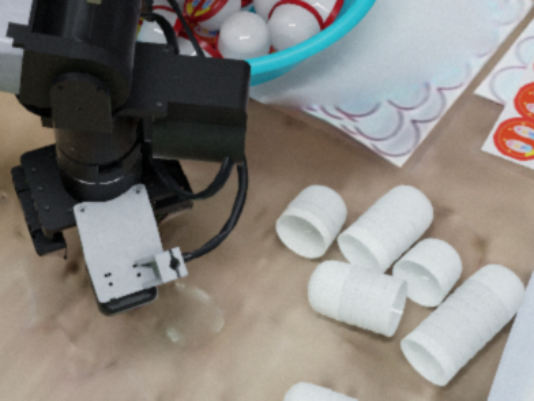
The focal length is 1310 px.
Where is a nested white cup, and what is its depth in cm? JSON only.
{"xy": [436, 332], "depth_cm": 98.2}
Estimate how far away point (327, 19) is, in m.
1.125
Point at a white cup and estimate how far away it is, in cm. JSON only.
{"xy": [327, 218], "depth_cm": 103.9}
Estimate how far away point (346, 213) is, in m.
1.062
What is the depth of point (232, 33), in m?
1.110
